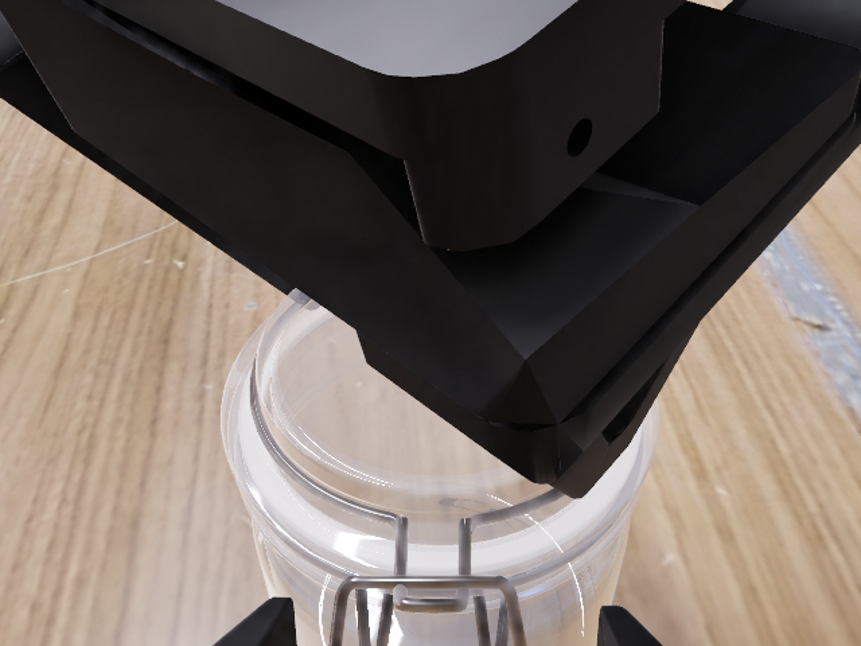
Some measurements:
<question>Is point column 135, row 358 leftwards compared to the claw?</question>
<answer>yes</answer>
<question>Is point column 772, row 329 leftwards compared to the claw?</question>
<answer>no</answer>
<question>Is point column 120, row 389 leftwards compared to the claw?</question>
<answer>yes</answer>
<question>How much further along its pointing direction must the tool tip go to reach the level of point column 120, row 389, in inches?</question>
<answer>~5.8in</answer>
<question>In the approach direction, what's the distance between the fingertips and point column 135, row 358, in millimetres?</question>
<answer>~162mm</answer>
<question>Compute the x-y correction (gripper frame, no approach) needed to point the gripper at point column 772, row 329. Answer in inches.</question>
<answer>right: 4.2in, down: 1.0in</answer>
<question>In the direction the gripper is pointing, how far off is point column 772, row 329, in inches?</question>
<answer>~7.1in</answer>
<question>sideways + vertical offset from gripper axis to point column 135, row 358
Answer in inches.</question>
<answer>left: 4.2in, down: 1.3in</answer>
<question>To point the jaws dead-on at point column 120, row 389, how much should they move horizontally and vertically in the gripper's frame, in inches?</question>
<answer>left: 4.2in, down: 1.5in</answer>
